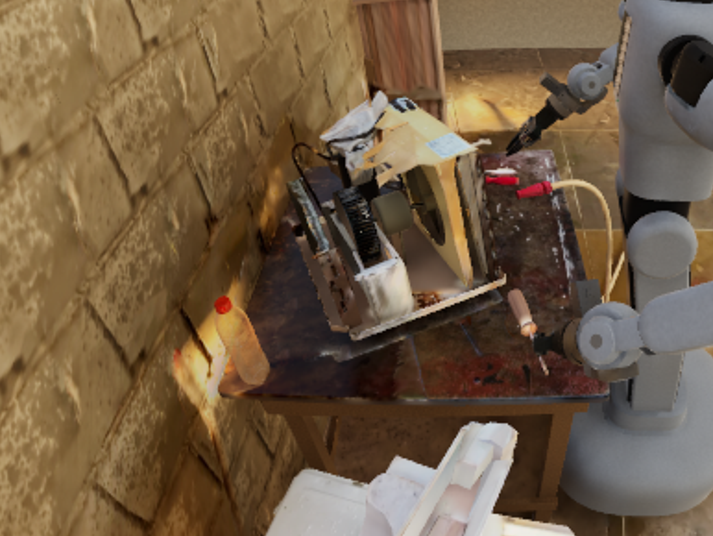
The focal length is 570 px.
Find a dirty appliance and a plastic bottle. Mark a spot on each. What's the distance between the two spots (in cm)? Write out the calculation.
Dirty appliance: at (379, 270), depth: about 106.5 cm
Plastic bottle: at (235, 326), depth: about 103.0 cm
Offset in the image plane: about 28.7 cm
Depth offset = 106.5 - 103.0 = 3.5 cm
Total distance = sqrt(offset in the image plane^2 + depth offset^2) = sqrt(28.7^2 + 3.5^2) = 28.9 cm
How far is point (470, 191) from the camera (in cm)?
103.0
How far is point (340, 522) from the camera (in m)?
0.820
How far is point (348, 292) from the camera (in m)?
1.086
